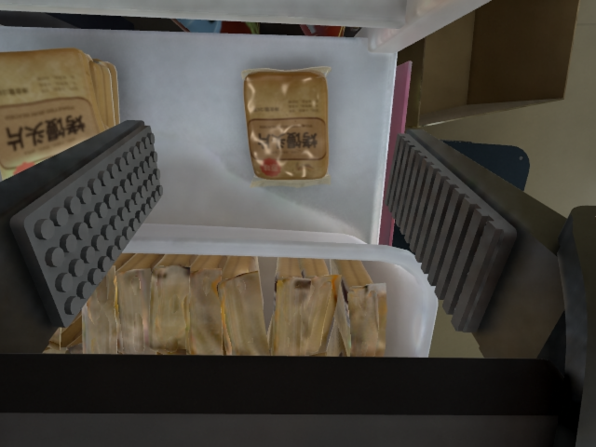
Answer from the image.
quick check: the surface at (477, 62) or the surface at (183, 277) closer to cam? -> the surface at (183, 277)
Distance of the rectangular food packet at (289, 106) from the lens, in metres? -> approx. 0.213 meters
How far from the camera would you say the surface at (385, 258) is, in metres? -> approx. 0.178 meters
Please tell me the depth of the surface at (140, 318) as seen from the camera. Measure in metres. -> approx. 0.201 meters
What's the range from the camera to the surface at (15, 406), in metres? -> approx. 0.024 meters
